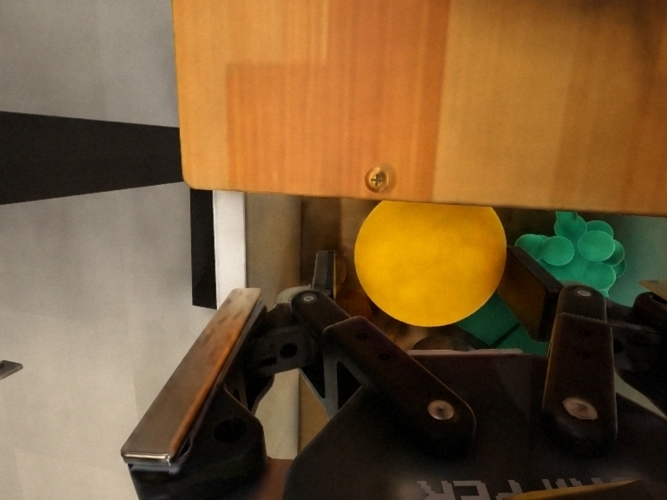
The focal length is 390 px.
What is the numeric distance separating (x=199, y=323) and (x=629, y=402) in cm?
82.9

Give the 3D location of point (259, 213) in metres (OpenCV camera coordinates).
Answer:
(-0.028, -0.014, 0.148)

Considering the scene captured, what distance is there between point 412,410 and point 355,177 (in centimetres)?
6.4

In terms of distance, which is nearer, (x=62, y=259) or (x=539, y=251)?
(x=539, y=251)

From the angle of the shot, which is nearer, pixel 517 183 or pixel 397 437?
pixel 397 437

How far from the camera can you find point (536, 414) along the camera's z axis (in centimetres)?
7.9

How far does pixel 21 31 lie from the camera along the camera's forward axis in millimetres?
757

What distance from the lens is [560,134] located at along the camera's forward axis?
97 millimetres

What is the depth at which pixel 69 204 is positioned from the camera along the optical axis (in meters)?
0.83

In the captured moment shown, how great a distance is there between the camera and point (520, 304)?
0.474 feet

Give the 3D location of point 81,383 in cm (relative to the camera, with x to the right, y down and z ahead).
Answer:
(-60.7, 32.1, 93.8)

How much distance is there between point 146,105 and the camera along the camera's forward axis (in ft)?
2.42

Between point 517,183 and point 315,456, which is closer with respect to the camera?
point 315,456

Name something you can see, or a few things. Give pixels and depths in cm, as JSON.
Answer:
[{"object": "yellow rounded toy", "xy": [435, 240], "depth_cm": 14.0}]

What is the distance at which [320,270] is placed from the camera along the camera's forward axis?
0.469 feet

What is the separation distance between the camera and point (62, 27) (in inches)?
28.99

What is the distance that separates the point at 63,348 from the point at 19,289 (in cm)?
17.0

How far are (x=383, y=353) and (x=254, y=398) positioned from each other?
4.7cm
